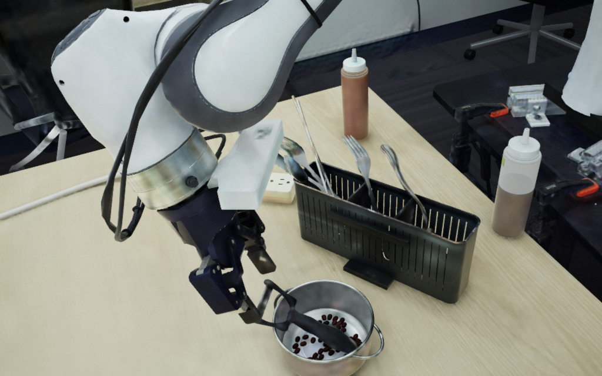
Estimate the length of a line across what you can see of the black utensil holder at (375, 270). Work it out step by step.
Actual span ≈ 25.4 cm
Opposite edges: (297, 206), (470, 265)
Span in the image = sqrt((470 - 297)^2 + (265 - 206)^2) = 183 px
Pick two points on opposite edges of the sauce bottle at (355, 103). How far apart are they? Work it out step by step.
Actual span ≈ 4.8 cm
Opposite edges: (342, 104), (368, 103)
Span in the image = sqrt((368 - 342)^2 + (104 - 103)^2) = 26 px
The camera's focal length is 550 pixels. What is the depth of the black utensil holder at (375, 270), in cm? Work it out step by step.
Distance from the camera = focal length * actual span / span in the image = 550 * 25.4 / 183 = 76.3 cm
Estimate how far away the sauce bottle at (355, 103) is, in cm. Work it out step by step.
Distance from the camera = focal length * actual span / span in the image = 550 * 4.8 / 26 = 101.5 cm
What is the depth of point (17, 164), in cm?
217.0
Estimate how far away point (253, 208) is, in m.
0.500
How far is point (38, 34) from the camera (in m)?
1.581
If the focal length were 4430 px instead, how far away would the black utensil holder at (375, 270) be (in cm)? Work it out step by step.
Distance from the camera = focal length * actual span / span in the image = 4430 * 25.4 / 183 = 614.9 cm
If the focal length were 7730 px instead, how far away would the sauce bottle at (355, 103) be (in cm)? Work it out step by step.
Distance from the camera = focal length * actual span / span in the image = 7730 * 4.8 / 26 = 1427.1 cm
